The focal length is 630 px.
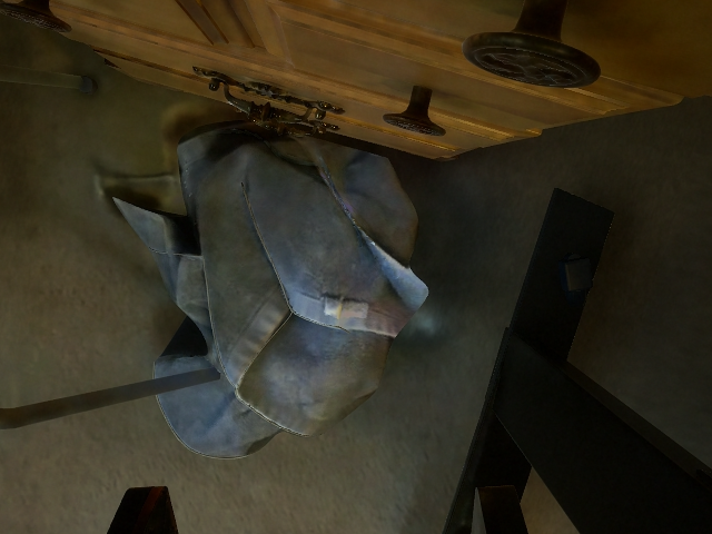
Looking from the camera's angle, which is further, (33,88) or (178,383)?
(33,88)

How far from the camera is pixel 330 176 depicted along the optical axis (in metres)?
0.674

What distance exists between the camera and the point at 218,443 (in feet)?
2.332

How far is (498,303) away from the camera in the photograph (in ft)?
2.794

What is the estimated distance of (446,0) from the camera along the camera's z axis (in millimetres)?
167

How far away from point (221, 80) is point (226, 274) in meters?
0.233

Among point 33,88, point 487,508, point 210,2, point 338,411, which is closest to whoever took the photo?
point 487,508

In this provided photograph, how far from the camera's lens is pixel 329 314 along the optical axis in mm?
613

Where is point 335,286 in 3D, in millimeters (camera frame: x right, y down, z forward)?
(-20, 19, 622)

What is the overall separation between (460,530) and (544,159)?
0.485 m

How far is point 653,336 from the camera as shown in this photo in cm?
86.9

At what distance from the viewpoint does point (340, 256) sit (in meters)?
0.629

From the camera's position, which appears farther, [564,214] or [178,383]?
[564,214]

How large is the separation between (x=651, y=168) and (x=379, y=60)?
686 mm

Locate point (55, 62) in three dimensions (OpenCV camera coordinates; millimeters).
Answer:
(-369, -251, 783)

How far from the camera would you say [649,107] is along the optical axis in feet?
0.821

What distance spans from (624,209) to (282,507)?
0.622 meters
